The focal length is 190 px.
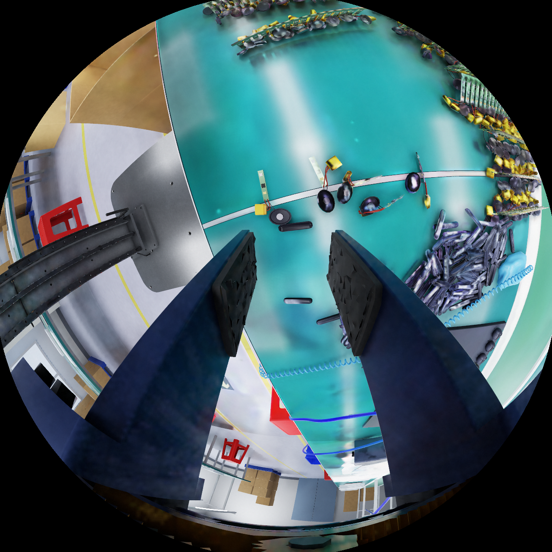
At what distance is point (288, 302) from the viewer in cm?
18.9

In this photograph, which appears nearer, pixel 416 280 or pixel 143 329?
pixel 416 280

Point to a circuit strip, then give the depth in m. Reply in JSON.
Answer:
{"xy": [487, 211], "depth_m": 0.102}

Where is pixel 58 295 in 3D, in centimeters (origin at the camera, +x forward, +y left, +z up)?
(26.2, 54.1, -4.9)

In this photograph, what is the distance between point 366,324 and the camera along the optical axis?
4.6cm

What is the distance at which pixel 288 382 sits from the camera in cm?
25.6

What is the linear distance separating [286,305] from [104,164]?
1.68 m

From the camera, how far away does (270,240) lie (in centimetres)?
16.9

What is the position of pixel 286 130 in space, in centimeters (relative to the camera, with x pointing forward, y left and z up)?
(12.5, -0.8, 11.5)

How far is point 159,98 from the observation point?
379mm

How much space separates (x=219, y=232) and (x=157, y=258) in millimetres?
614

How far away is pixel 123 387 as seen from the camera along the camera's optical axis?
1.7 cm

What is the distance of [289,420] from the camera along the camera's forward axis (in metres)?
0.86

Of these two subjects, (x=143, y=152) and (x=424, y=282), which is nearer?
(x=424, y=282)

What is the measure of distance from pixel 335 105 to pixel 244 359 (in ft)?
4.90

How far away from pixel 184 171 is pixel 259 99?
9.5cm

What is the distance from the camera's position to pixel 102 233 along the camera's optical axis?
1.449 feet

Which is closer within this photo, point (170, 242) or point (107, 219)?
point (170, 242)
